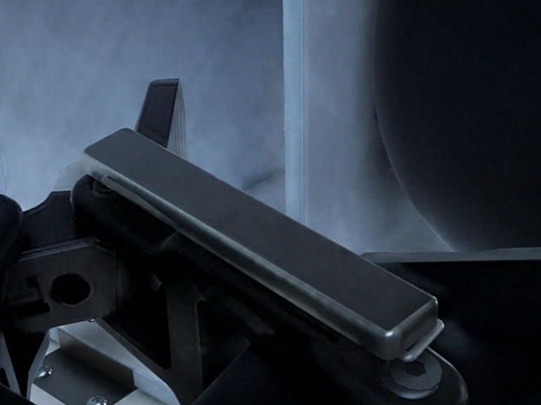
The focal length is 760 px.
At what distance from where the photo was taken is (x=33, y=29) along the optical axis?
0.288 meters

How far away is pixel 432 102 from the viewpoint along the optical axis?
17.8 centimetres

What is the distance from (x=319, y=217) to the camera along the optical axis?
8.48 inches

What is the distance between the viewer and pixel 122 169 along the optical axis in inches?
4.16

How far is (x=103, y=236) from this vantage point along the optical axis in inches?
4.26

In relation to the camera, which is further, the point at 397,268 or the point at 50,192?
the point at 50,192

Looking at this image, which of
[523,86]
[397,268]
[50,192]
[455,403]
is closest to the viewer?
[455,403]

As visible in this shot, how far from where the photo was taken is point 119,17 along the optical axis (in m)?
0.321

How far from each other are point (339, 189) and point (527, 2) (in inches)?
3.24

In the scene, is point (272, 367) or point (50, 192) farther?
point (50, 192)

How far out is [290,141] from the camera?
0.659 ft

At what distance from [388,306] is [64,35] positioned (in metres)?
0.258

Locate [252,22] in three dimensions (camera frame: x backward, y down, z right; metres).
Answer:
(-0.392, -0.093, -0.009)

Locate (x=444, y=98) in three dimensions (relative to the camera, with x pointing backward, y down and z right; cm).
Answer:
(-17.4, -2.4, 4.0)

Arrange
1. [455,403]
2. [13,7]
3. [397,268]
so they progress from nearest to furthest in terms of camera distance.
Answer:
[455,403] → [397,268] → [13,7]

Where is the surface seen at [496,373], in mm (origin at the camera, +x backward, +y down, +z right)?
(-85, 19, 25)

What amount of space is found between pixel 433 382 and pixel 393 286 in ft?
0.034

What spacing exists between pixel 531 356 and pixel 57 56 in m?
0.254

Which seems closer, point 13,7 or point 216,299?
point 216,299

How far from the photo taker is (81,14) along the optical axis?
0.998 ft

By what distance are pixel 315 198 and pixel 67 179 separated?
97 mm

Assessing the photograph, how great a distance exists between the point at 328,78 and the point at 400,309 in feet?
0.443

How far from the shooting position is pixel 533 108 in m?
0.157
